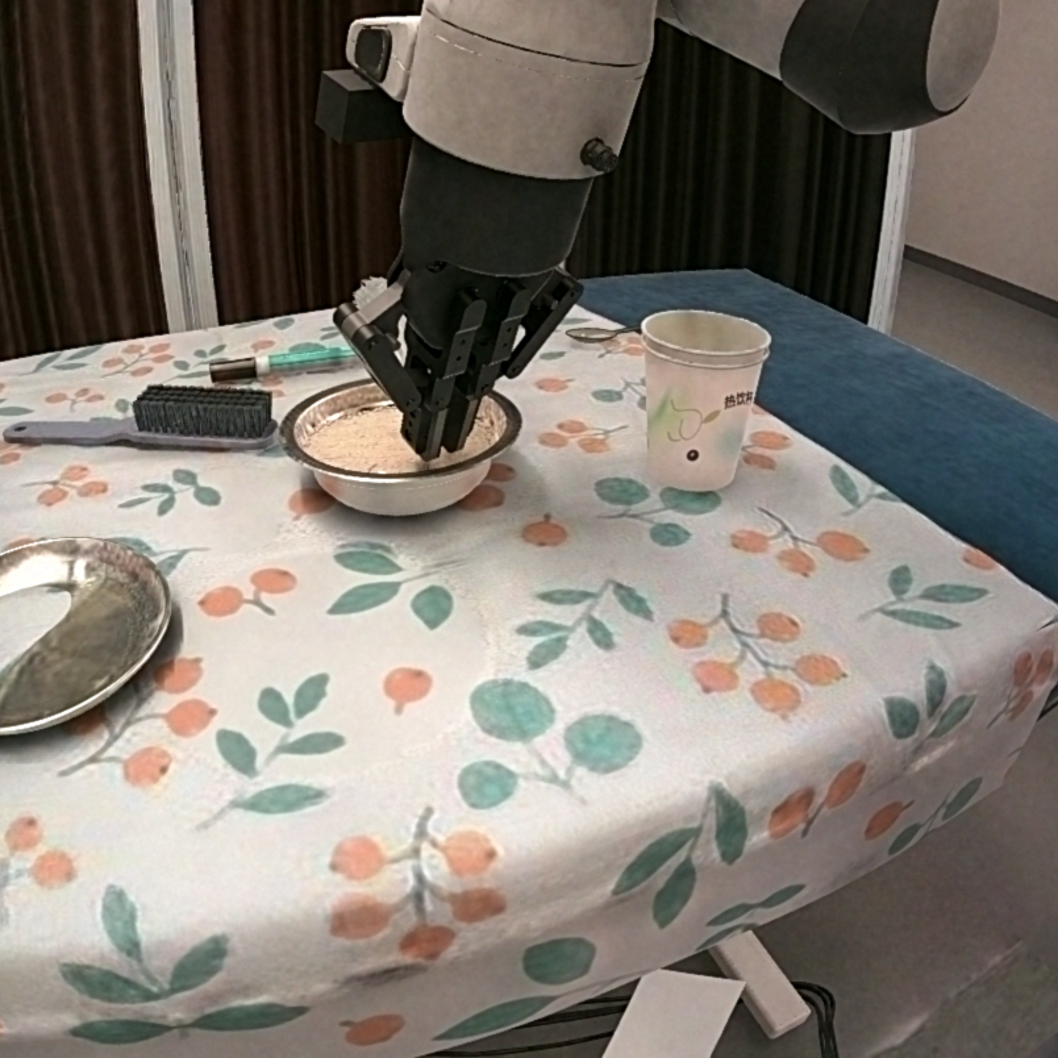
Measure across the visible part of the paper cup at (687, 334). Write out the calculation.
Real size ≈ 6.9 cm
Opposite edges: (641, 329), (768, 345)
Size in pixels = √((768 − 641)² + (345 − 329)²) = 128 px
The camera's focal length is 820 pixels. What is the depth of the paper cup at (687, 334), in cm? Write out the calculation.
Depth = focal length × real size ÷ size in pixels = 820 × 6.9 ÷ 128 = 44.2 cm
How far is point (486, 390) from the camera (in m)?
0.400
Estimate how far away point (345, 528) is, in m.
0.420
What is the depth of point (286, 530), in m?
0.416
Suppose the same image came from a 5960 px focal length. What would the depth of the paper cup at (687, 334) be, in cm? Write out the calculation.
Depth = focal length × real size ÷ size in pixels = 5960 × 6.9 ÷ 128 = 321.3 cm
